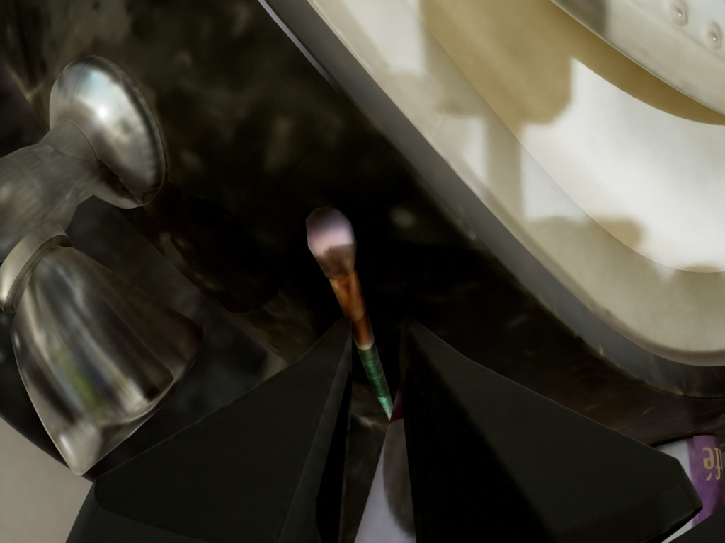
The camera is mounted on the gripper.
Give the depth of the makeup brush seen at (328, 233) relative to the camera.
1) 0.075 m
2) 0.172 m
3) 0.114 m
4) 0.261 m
1
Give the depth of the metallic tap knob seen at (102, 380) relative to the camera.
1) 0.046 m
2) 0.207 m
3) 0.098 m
1
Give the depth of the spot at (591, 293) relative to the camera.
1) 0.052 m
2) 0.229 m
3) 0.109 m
3
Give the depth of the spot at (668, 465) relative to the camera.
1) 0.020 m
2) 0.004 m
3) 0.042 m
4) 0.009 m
1
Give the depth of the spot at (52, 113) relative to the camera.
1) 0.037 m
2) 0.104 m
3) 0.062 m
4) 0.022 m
3
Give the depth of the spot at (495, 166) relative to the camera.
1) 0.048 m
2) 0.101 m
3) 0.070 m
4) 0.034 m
2
